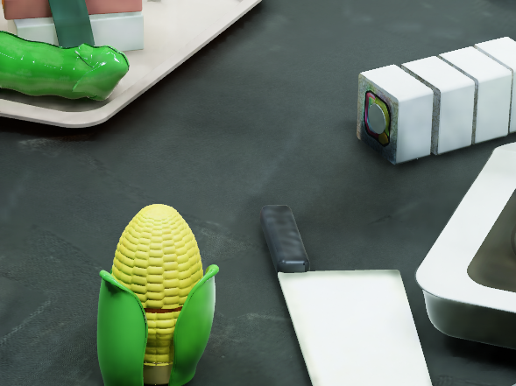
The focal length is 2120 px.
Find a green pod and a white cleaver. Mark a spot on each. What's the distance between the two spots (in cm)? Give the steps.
Green pod: pixel (37, 74), depth ≈ 110.7 cm
White cleaver: pixel (337, 319), depth ≈ 93.4 cm
Difference across the image ≈ 19.9 cm
Depth difference = 110.7 - 93.4 = 17.3 cm
Total distance = √(difference across the image² + depth difference²) = √(19.9² + 17.3²) = 26.4 cm
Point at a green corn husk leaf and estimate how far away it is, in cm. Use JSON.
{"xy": [116, 328], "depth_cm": 86.6}
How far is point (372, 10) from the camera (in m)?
1.243
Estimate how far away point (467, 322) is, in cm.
90.5
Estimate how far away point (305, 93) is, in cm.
114.4
